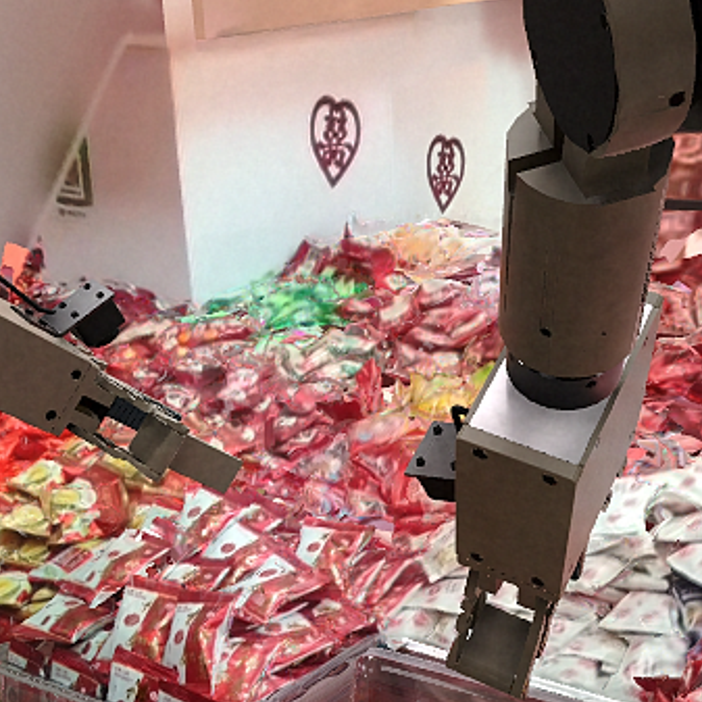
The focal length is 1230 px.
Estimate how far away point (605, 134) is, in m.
0.285
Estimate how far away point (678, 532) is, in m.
0.860
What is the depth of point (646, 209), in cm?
31.6
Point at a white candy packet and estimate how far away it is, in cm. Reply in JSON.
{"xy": [638, 605], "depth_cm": 84.4}
